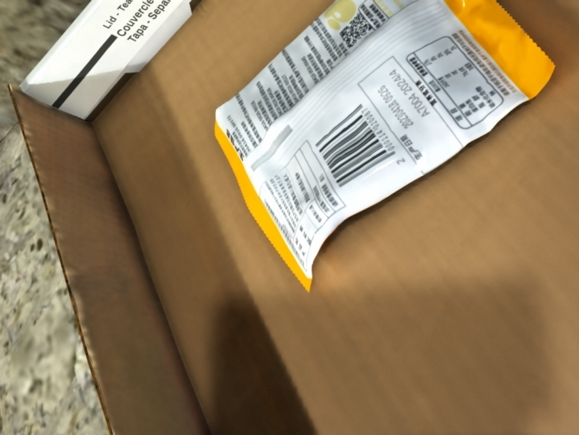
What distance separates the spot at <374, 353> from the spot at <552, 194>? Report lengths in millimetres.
72 mm
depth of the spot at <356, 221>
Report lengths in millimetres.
242 mm
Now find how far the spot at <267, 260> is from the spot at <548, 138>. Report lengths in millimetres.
106 mm
